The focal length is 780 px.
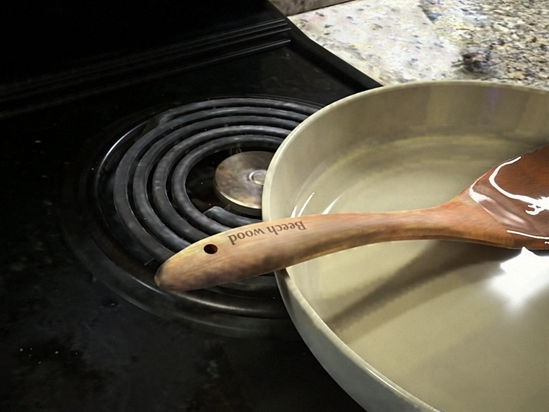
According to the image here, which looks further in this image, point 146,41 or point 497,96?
point 146,41

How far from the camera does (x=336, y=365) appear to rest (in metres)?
0.320

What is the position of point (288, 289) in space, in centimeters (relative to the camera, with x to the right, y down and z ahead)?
(0.6, 3.5, 33.1)

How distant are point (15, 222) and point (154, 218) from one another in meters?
0.078

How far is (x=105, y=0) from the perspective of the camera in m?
0.584

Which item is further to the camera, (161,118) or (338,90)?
(338,90)

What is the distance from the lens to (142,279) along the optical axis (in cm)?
41.0

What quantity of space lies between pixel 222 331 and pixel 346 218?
0.087 meters

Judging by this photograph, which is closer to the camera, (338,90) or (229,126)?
(229,126)

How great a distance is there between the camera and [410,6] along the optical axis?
0.876 metres

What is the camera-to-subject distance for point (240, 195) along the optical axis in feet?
1.526

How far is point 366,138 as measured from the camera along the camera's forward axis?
1.582ft

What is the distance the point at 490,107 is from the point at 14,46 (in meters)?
0.333

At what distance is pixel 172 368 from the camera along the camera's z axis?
36.9cm

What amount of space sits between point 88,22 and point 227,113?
5.49 inches

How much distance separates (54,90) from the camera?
54.6cm

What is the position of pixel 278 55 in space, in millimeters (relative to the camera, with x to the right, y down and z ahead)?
(3, -122, 636)
